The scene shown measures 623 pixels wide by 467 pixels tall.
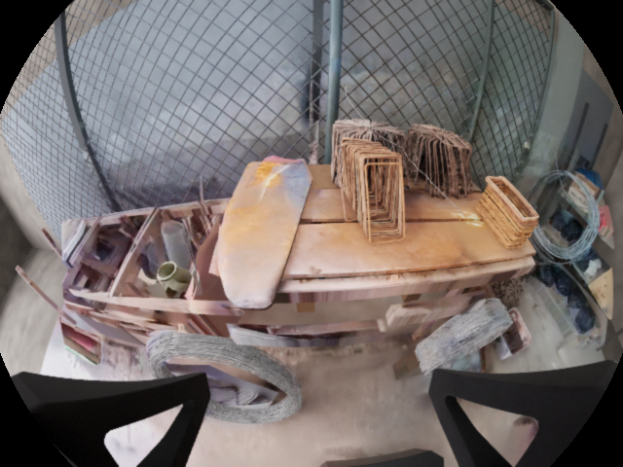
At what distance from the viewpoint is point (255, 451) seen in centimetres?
81.5

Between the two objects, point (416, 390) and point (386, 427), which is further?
point (416, 390)

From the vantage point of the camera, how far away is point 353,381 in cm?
113.4

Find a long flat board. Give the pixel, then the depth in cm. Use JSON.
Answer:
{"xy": [274, 201], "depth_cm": 66.4}

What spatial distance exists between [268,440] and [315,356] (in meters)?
0.598

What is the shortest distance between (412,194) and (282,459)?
1.425 m

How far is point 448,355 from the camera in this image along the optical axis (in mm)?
619

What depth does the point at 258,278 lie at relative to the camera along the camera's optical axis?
0.455 m

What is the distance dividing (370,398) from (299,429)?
439 millimetres

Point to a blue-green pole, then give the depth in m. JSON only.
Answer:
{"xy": [336, 32], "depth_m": 0.571}

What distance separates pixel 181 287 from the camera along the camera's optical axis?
0.653 metres

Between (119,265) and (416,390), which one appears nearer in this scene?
(119,265)

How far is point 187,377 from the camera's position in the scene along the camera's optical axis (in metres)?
0.066

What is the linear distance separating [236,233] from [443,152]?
0.732 m

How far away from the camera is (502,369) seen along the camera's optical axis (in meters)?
1.019

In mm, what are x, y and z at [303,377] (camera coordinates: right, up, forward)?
(-48, -841, 1166)

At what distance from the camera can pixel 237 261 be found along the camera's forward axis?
49.7cm

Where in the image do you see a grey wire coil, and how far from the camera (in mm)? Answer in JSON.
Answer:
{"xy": [468, 325], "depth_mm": 599}

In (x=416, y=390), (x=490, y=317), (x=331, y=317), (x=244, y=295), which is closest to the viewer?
(x=244, y=295)

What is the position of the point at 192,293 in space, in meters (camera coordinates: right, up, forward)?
(-0.395, -0.198, 0.674)
